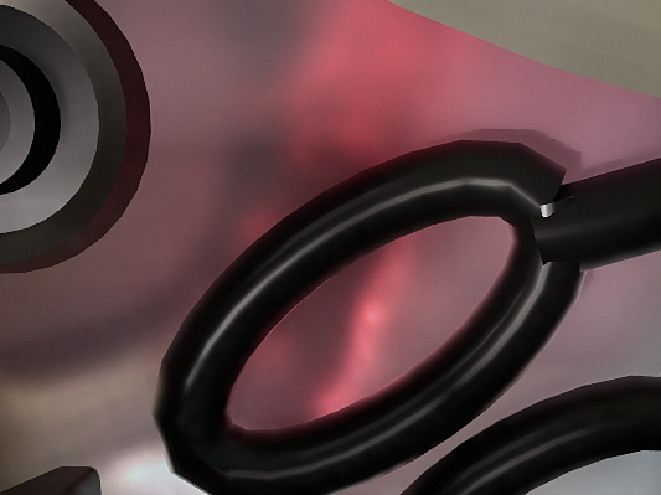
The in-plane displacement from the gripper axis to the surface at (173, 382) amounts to 3.8 cm to the left and 1.0 cm up.
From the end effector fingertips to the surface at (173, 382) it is 4.2 cm.
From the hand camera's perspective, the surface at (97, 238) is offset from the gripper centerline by 2.7 cm up.
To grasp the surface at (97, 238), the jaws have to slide left.
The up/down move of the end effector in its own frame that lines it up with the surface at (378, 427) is 0.5 cm up.
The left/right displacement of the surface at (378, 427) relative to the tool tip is 1.1 cm to the left.
